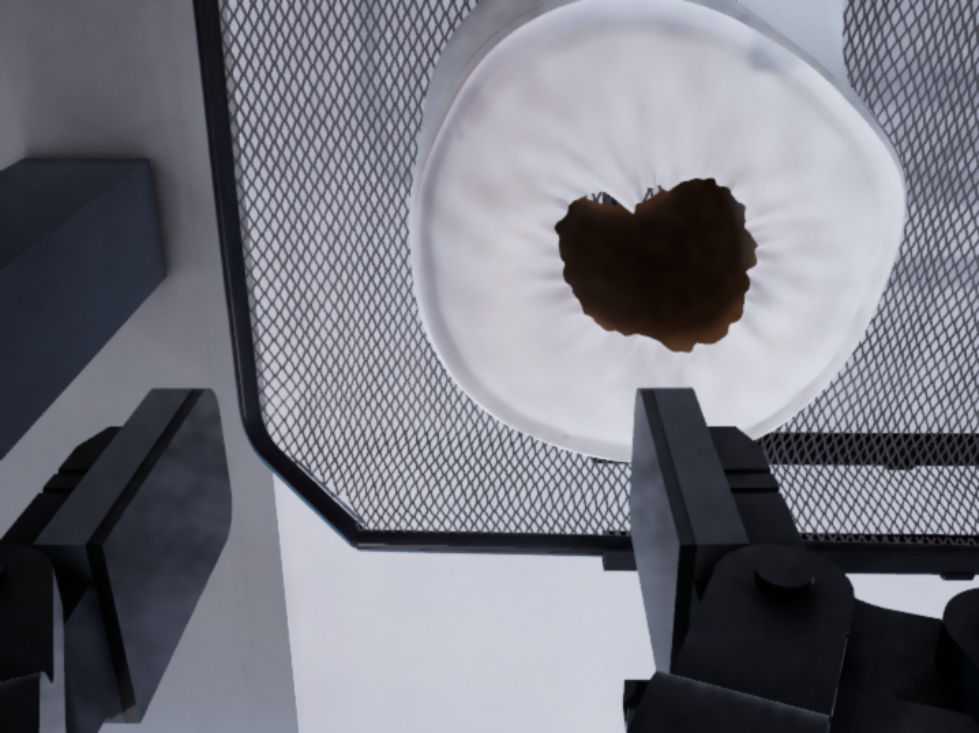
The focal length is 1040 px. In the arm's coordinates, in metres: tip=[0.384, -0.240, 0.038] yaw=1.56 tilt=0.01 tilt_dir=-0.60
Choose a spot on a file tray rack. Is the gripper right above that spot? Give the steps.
File tray rack: at (880, 563)
Going straight down, the gripper lands at: (460, 266)
Offset right in the picture: about 0.119 m
Offset up in the picture: about -0.118 m
Picture right, in the arm's axes = (cos(yaw), sin(yaw)) = (cos(1.56), sin(1.56)) = (0.011, 1.000)
Picture up, in the arm's axes = (-sin(yaw), cos(yaw)) = (-1.000, 0.011)
Move = offset right * picture right + offset up * picture up = 0.119 * (0.011, 1.000) + (-0.118) * (-1.000, 0.011) = (0.119, 0.118) m
Target = tip + move = (0.384, -0.240) + (0.119, 0.118) = (0.503, -0.122) m
Length of the move = sqrt(0.119^2 + 0.118^2) = 0.168 m
Lined up (within 0.02 m)? 0.168 >= 0.02, so no
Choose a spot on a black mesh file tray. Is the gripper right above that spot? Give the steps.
Black mesh file tray: at (252, 416)
Going straight down, the gripper lands at: (460, 266)
Offset right in the picture: about -0.074 m
Offset up in the picture: about -0.087 m
Picture right, in the arm's axes = (cos(yaw), sin(yaw)) = (cos(1.56), sin(1.56)) = (0.011, 1.000)
Picture up, in the arm's axes = (-sin(yaw), cos(yaw)) = (-1.000, 0.011)
Move = offset right * picture right + offset up * picture up = -0.074 * (0.011, 1.000) + (-0.087) * (-1.000, 0.011) = (0.086, -0.075) m
Target = tip + move = (0.384, -0.240) + (0.086, -0.075) = (0.470, -0.315) m
Length of the move = sqrt(0.086^2 + (-0.075)^2) = 0.114 m
Lined up (within 0.02 m)? 0.114 >= 0.02, so no
